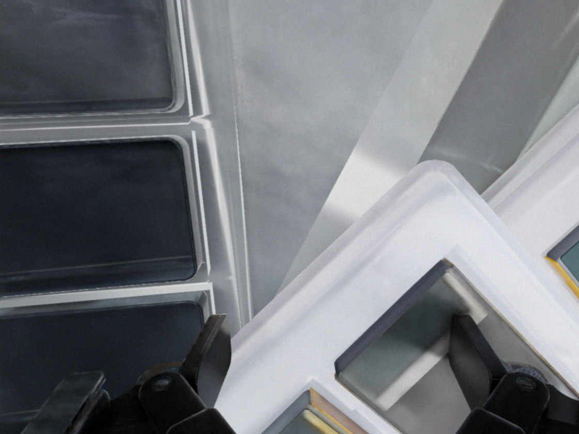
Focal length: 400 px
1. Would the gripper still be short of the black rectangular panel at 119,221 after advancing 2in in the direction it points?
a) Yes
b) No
b
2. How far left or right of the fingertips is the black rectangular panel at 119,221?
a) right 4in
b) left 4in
b
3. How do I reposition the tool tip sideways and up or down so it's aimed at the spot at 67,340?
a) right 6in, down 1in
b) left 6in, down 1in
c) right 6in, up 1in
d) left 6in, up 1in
b
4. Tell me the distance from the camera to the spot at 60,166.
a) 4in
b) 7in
b
